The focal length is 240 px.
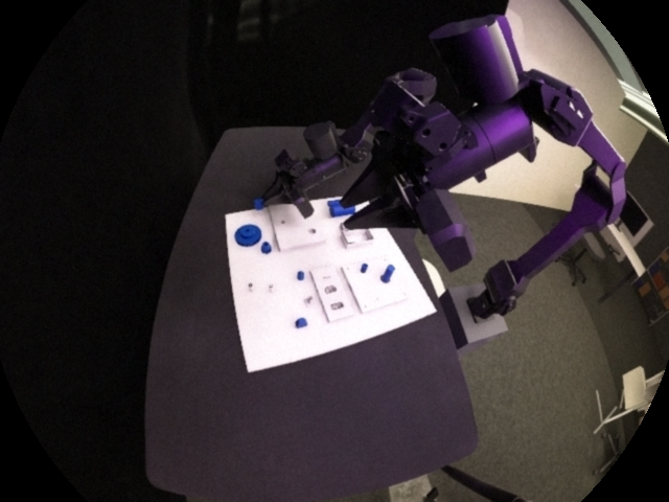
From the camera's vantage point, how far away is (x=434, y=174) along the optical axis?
182 mm

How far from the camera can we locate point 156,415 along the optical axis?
0.26 m

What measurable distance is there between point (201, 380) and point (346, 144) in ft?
1.77

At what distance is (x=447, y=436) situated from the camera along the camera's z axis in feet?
1.01

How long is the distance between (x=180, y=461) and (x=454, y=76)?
1.924 ft

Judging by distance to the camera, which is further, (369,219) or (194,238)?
(194,238)

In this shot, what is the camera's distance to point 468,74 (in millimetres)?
122

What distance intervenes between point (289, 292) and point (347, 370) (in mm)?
182

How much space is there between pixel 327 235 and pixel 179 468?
56.3 cm

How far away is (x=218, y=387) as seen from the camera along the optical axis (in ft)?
1.07

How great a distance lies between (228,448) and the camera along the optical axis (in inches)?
10.36

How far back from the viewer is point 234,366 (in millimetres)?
354

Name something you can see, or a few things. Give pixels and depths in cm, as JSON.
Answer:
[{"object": "large blue disc", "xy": [249, 235], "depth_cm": 50.3}]

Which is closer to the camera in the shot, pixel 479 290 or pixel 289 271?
pixel 289 271

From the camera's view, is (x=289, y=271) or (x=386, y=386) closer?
(x=386, y=386)

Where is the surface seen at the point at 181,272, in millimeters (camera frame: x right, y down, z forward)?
(-329, 46, 448)

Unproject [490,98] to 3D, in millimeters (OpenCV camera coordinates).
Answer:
(117, -114, 129)

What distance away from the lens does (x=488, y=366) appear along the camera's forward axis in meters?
1.22
